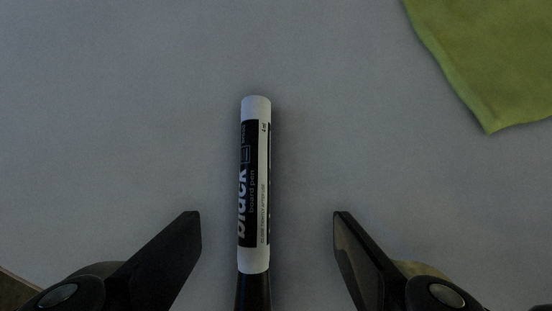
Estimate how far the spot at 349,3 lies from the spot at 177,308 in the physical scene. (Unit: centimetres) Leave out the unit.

22.3

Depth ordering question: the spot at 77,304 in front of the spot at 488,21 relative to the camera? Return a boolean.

true

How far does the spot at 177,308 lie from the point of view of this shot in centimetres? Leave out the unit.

9.3

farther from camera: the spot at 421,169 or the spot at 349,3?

spot at 349,3

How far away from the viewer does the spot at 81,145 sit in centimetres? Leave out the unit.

10.9

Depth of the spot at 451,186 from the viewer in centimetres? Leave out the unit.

10.7

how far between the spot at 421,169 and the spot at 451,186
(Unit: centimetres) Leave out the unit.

1.9

